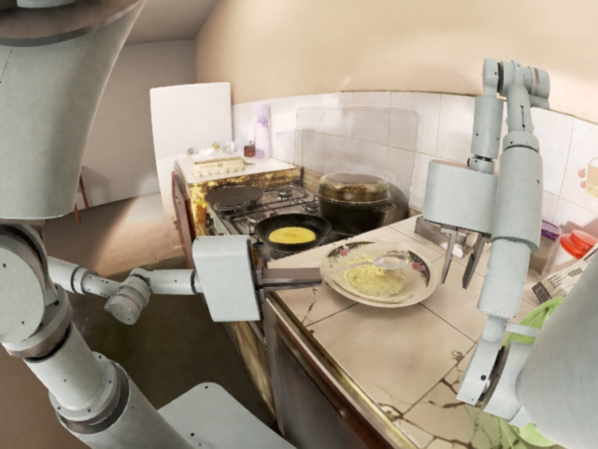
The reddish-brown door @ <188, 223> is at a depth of 129.2 centimeters.
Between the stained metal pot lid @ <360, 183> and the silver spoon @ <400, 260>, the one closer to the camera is the silver spoon.
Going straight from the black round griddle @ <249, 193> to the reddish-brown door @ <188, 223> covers 38.5 centimeters.
